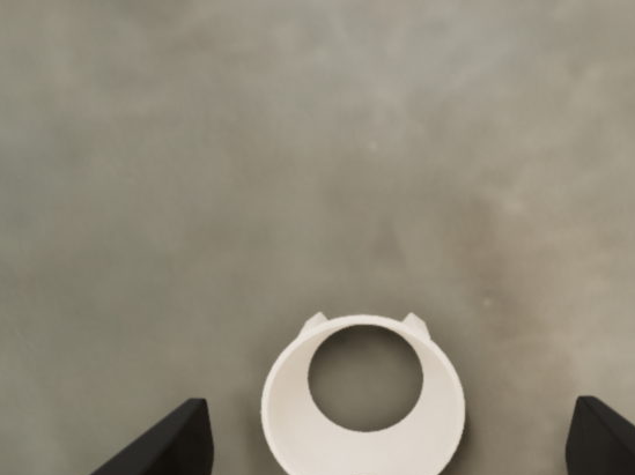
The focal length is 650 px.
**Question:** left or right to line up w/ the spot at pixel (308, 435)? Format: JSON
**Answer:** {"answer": "left"}

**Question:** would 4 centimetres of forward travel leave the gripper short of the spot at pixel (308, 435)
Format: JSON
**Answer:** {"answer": false}

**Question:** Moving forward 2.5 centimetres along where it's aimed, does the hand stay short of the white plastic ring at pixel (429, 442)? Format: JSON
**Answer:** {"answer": false}

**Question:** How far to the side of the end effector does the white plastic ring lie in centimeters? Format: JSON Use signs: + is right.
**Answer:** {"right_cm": 0.8}

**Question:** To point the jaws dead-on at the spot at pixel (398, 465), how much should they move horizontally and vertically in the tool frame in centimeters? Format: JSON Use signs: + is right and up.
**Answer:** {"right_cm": 0.2, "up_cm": -2.1}

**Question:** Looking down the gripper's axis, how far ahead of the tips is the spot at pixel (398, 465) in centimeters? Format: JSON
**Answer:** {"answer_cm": 1.0}

